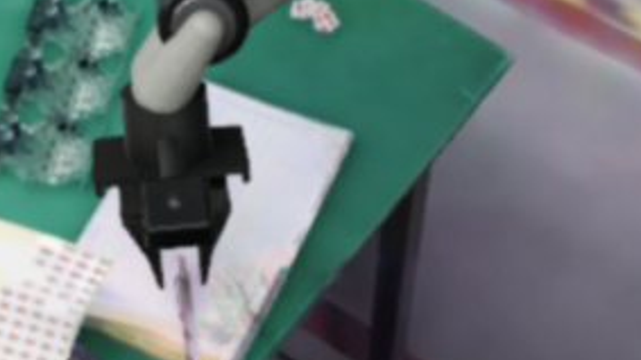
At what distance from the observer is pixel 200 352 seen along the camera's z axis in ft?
3.702

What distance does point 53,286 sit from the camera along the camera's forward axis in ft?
3.531

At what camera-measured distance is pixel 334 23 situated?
51.12 inches

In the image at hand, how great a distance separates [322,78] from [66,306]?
0.309 meters

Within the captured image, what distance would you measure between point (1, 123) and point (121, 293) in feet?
0.567

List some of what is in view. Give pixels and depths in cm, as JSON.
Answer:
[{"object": "writing utensil", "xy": [184, 318], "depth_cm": 113.4}, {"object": "small red white scrap", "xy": [313, 7], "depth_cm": 130.7}, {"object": "circuit board", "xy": [82, 93], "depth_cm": 125.3}]

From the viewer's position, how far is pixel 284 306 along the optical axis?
1.158m

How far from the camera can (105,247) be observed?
1.173 m

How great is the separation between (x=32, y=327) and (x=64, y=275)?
0.042 metres

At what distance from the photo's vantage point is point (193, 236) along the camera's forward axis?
1.002 metres

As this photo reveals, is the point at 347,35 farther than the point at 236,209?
Yes

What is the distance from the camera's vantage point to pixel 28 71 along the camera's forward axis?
4.050ft

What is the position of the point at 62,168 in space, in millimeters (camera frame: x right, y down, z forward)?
(-191, -8, 1214)

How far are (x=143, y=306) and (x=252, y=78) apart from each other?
22.0 cm

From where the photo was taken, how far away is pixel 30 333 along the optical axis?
1.063 meters

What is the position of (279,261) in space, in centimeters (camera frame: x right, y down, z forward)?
(-2.9, 5.8, 117.0)
